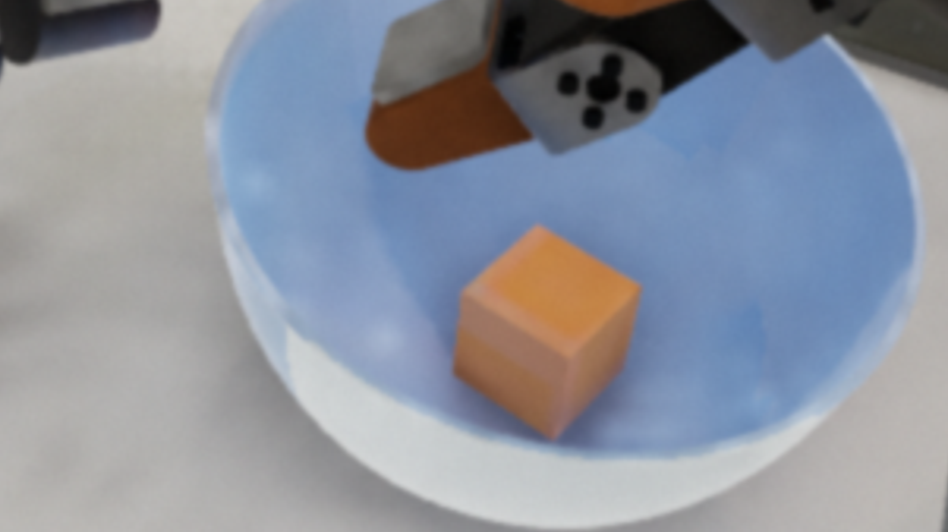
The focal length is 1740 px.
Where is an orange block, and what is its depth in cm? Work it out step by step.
Location: (574, 303)
Opposite edges: (495, 402), (591, 255)
Span in the image = sqrt((591 - 495)^2 + (402 - 255)^2) = 176 px
Physical span: about 4.0 cm
Depth = focal length * physical span / span in the image = 1740 * 4.0 / 176 = 39.5 cm
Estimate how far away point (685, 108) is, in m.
0.418
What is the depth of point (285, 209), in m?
0.394
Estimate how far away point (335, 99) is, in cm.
40.4
